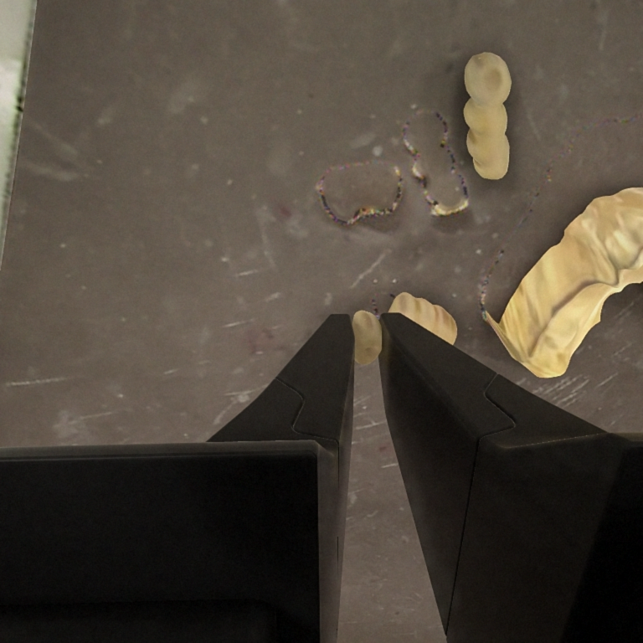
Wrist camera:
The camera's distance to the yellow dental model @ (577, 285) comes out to 12.7 cm.
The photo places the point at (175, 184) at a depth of 13.4 cm.
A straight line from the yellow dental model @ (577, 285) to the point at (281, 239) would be 7.4 cm long.
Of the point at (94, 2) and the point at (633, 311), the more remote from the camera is the point at (633, 311).
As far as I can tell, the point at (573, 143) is 13.4 cm from the camera.
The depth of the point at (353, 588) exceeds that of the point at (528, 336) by 6.7 cm.
